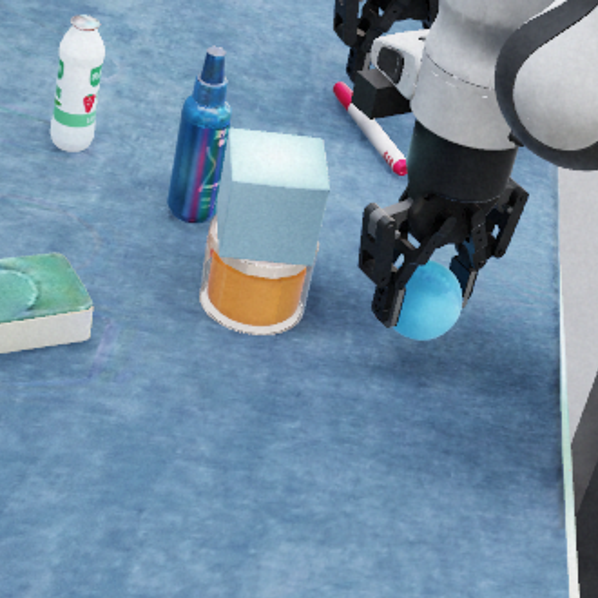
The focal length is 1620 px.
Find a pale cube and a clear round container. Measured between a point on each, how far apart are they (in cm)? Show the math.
Pale cube: at (260, 180), depth ≈ 116.2 cm
Clear round container: at (285, 308), depth ≈ 123.7 cm
Difference in the image plane ≈ 8.9 cm
Depth difference = 123.7 - 116.2 = 7.5 cm
Straight-line distance = sqrt(difference in the image plane^2 + depth difference^2) = sqrt(8.9^2 + 7.5^2) = 11.6 cm
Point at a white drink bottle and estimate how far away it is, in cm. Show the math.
Location: (75, 87)
Opposite edges: (70, 152), (86, 14)
Size in the image = sqrt((86 - 70)^2 + (152 - 14)^2) = 139 px
Actual size ≈ 11.9 cm
Distance = focal length * actual size / size in the image = 1620 * 11.9 / 139 = 138.7 cm
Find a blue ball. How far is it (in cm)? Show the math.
Location: (443, 299)
Opposite edges: (420, 340), (443, 264)
Size in the image = sqrt((443 - 420)^2 + (340 - 264)^2) = 79 px
Actual size ≈ 5.9 cm
Distance = focal length * actual size / size in the image = 1620 * 5.9 / 79 = 121.0 cm
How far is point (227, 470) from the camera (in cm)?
111.9
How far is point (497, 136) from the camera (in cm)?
109.0
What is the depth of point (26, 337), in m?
1.163
